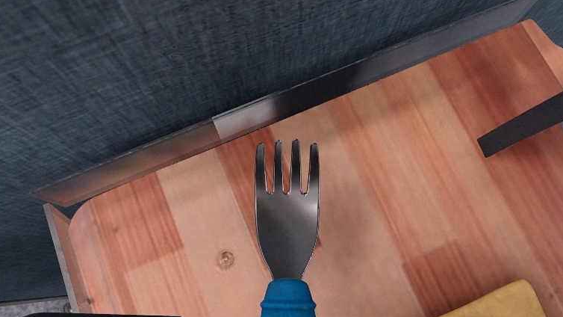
Operator: What is the true 3D distance from the utensil at (292, 235) to point (503, 256) (metres)? A rough figure will do.
Robot: 0.12
Operator: Estimate the distance between the camera and the utensil at (292, 235). In metres, please. A rough figure will do.
Robot: 0.16
Operator: Estimate the distance that separates point (270, 146) and point (342, 140). In metres, please. A rough figure will do.
Robot: 0.04
Operator: For this image, determine the depth of point (496, 203). In metres, please. A rough figure will do.
Robot: 0.22
Operator: Depth estimate for point (342, 140), please. In metres, please. A rough figure will do.
Robot: 0.23
Operator: Say how far point (90, 232) is from point (124, 296). In metres, please. A rough figure will do.
Robot: 0.03
